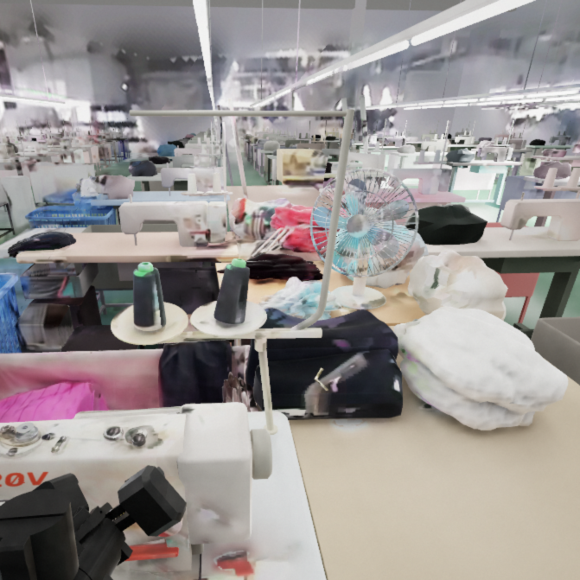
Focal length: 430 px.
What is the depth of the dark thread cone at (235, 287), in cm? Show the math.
Actual size ≈ 12.0 cm
Opposite edges: (227, 323), (242, 259)
Size in the image = sqrt((242 - 227)^2 + (323 - 259)^2) = 66 px
Depth = focal length * actual size / size in the image = 430 * 12.0 / 66 = 78.2 cm
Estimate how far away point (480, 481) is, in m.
0.880
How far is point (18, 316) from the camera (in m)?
1.995
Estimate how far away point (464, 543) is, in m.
0.754
